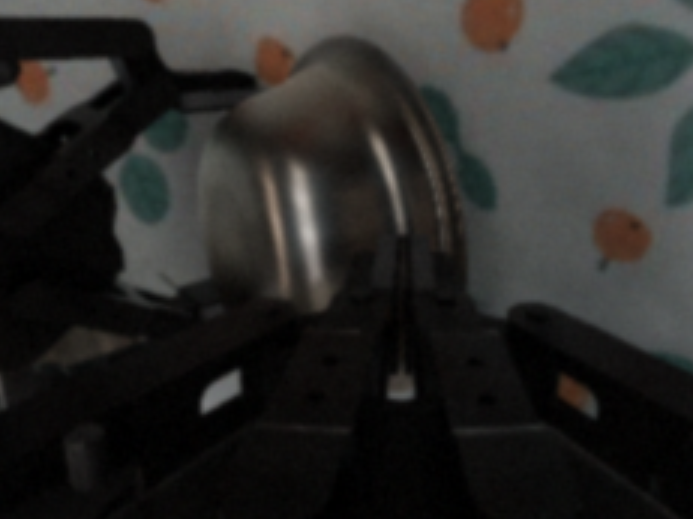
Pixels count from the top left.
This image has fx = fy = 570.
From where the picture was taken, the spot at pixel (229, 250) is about 8 inches away.
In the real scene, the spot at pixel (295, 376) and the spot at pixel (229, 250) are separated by 5 inches, point to point.
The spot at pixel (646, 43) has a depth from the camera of 7 inches.
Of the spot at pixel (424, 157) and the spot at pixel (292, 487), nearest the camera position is the spot at pixel (292, 487).
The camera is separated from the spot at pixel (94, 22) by 7 inches.
